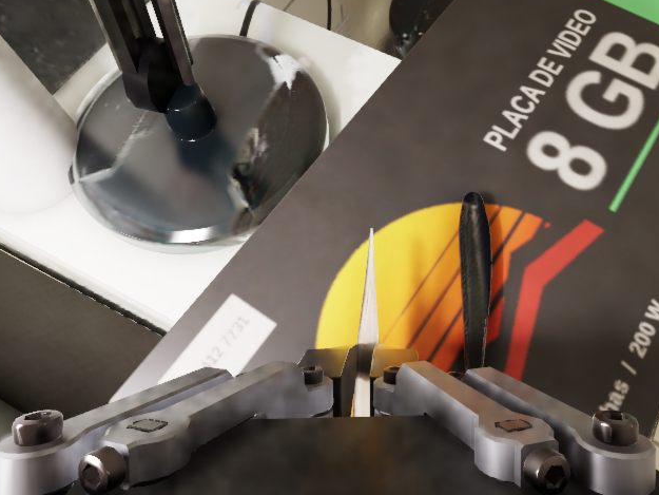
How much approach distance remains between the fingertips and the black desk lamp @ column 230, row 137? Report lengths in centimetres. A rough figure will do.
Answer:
13 cm
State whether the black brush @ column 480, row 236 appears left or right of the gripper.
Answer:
right
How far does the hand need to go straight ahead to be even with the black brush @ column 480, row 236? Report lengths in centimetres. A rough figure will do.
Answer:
3 cm
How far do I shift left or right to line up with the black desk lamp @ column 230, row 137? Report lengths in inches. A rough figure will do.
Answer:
3 in to the left
